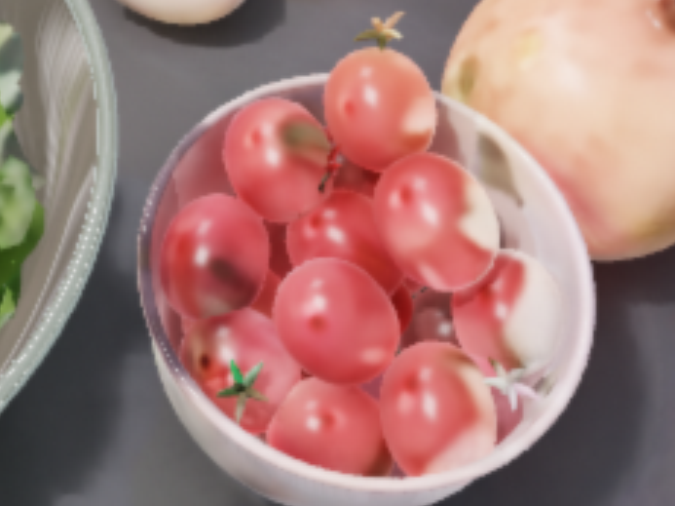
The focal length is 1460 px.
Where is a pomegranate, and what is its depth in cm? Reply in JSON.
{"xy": [620, 130], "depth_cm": 37.8}
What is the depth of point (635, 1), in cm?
39.4
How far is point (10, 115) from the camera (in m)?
0.363
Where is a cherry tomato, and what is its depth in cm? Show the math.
Location: (281, 171)
Edge pixels: (234, 114), (320, 201)
Size in pixels = √((320 - 234)² + (201 - 114)²) = 122 px
Real size ≈ 3.2 cm
Depth = focal length · real size / size in pixels = 1460 · 3.2 / 122 = 38.3 cm
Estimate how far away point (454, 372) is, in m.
0.340
